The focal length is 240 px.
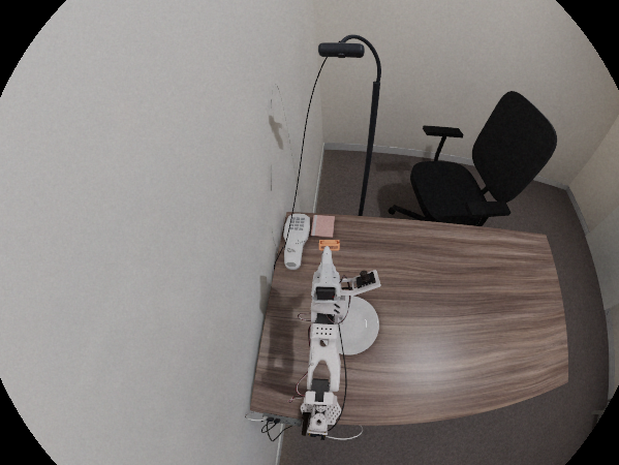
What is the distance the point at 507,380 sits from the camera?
0.458m

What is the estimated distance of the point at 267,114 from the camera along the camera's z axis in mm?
589

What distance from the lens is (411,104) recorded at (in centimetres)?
157.0

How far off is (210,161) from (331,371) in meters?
0.426

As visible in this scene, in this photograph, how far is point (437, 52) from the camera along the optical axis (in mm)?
1132

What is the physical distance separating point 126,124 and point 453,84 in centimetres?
199.3

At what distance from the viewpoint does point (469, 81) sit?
1.235 m

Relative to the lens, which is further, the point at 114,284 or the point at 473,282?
the point at 473,282

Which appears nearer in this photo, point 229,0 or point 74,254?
point 74,254

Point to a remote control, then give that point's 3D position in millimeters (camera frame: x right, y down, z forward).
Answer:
[303,222], at (-21, -34, 804)

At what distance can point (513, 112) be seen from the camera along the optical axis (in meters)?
0.774

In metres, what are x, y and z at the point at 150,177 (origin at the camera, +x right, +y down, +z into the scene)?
(-0.187, -0.066, 0.227)

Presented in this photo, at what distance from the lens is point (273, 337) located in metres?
0.637

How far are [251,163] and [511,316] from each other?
0.952m

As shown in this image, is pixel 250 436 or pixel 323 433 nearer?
pixel 323 433

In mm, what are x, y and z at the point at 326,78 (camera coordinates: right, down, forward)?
(122, -1166, 1508)

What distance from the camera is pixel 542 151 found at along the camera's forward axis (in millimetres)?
649

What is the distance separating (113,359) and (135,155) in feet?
0.728
